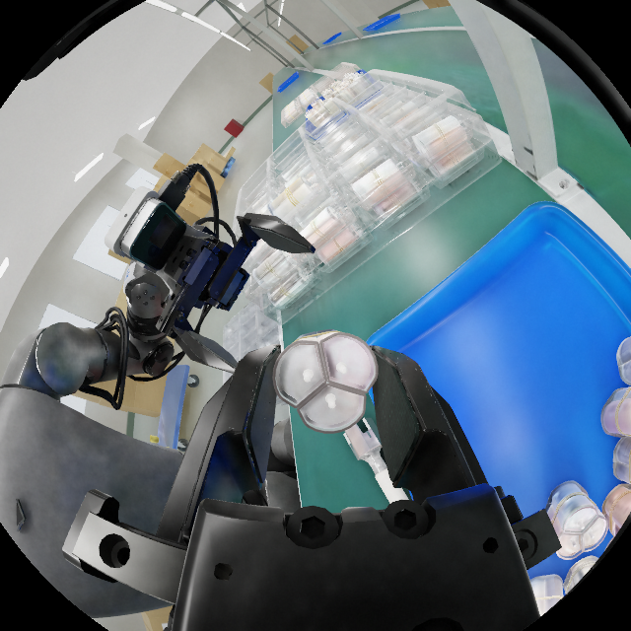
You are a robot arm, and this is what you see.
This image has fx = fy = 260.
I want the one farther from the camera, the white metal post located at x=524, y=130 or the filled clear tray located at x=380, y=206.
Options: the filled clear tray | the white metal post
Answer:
the filled clear tray
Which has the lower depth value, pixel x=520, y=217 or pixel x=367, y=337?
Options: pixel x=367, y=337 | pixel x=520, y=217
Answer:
pixel x=520, y=217
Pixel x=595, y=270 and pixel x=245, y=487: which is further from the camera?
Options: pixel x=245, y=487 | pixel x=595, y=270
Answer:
pixel x=595, y=270
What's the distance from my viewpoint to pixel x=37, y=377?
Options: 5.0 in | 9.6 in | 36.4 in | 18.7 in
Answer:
5.0 in
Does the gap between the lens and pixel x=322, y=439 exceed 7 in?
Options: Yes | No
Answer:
Yes
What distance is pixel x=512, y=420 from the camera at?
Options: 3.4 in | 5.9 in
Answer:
5.9 in
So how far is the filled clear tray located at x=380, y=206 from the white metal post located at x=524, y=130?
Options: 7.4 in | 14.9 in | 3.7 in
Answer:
7.4 in
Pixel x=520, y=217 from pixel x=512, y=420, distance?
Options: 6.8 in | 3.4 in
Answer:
6.8 in
